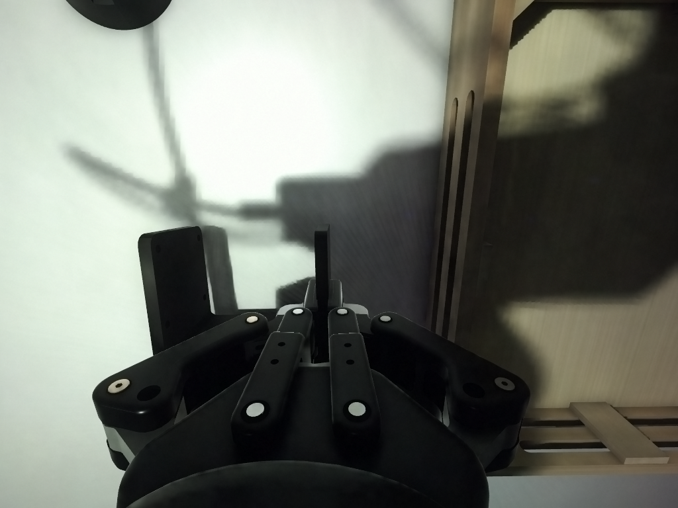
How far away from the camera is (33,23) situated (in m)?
0.168

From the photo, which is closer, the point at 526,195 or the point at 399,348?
the point at 399,348

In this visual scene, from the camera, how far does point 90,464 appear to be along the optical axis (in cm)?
25.9

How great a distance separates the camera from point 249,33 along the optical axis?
17.1 centimetres

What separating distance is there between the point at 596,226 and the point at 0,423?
0.483 metres

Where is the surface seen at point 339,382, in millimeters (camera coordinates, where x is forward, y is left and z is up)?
(82, 0, -36)

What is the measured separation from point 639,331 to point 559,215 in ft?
0.391

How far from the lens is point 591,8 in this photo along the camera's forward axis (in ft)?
0.550

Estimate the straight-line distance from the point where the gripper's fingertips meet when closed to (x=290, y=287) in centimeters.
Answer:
4.8

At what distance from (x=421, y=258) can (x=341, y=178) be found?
0.079m

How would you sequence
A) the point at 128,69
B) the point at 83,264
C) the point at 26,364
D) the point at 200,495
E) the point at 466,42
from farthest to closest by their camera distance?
the point at 26,364
the point at 83,264
the point at 128,69
the point at 466,42
the point at 200,495

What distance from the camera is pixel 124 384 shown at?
0.086 metres

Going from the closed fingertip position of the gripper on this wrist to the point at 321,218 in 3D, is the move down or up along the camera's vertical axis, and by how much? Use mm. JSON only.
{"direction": "up", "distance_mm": 48}

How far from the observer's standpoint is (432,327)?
0.698 ft

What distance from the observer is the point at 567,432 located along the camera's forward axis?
223 mm

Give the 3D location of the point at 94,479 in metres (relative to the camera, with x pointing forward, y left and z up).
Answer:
(0.264, 0.217, -0.201)

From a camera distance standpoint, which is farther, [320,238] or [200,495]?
[320,238]

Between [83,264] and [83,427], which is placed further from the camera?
[83,427]

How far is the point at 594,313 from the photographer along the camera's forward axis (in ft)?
0.728

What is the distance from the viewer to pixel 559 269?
21.2 centimetres

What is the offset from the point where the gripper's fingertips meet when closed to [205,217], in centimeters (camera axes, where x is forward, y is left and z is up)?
(2.5, 8.2, 4.8)

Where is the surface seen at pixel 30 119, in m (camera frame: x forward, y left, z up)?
(0.182, 0.188, 0.082)

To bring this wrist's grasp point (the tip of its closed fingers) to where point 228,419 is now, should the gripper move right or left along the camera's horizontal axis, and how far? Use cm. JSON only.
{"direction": "left", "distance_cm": 2.1}

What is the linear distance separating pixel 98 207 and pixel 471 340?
0.279 m

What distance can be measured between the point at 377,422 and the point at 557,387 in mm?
248

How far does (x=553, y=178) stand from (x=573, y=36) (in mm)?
80

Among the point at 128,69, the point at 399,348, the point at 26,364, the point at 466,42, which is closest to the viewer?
the point at 399,348
